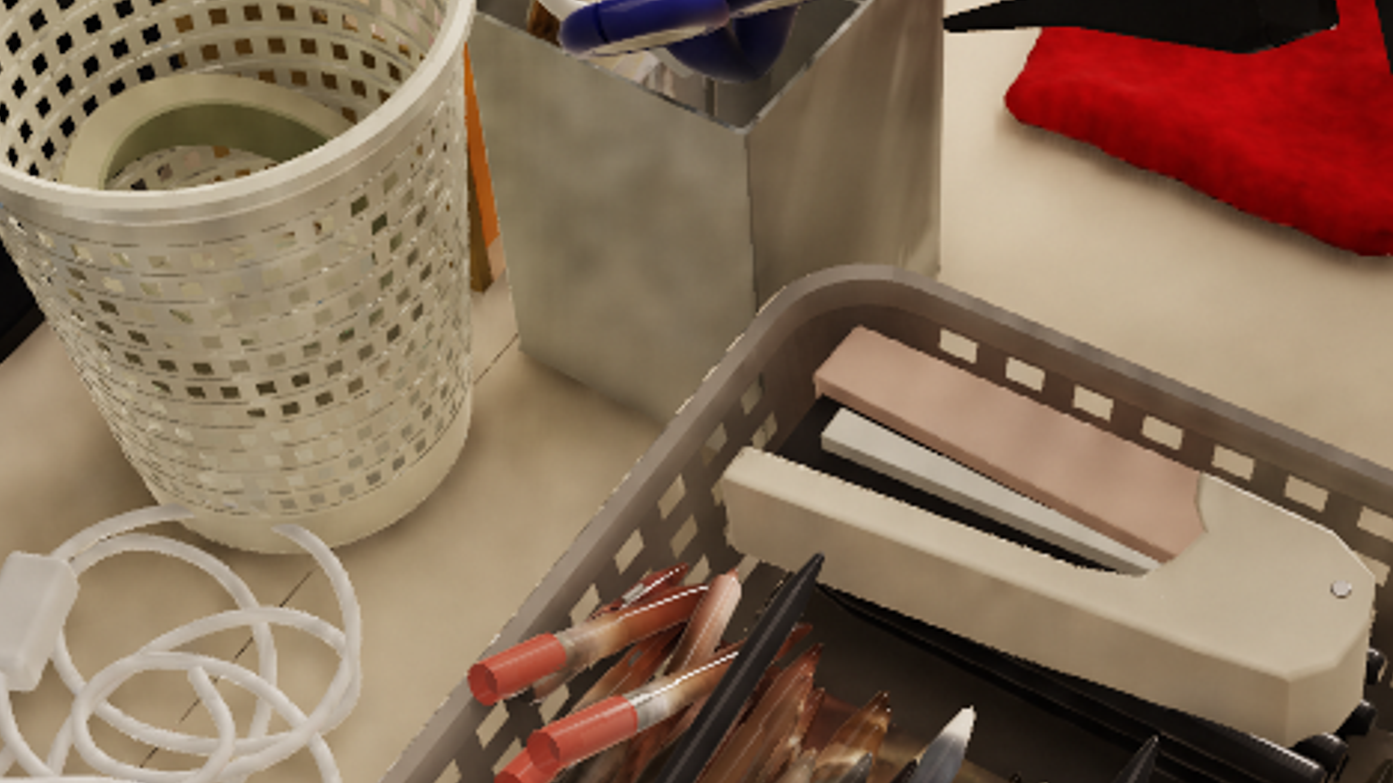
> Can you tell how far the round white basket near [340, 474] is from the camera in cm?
67.6 cm
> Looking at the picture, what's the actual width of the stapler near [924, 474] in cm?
5.9 cm
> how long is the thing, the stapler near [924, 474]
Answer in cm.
14.8 cm
